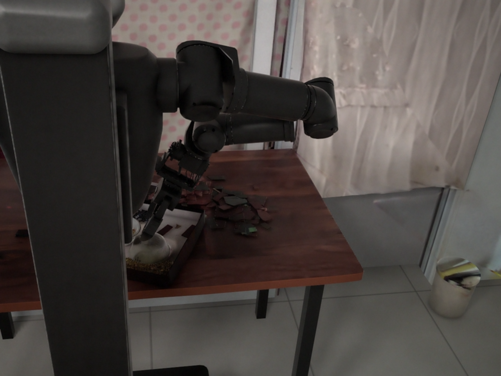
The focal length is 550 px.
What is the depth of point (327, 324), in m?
2.322
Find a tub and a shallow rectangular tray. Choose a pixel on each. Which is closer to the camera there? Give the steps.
Tub: at (455, 300), depth ~ 234.0 cm
Shallow rectangular tray: at (179, 217), depth ~ 161.4 cm
Comparison: 161.4 < 234.0
Closer to the camera: shallow rectangular tray
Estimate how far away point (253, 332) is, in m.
2.253
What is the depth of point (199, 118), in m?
1.061
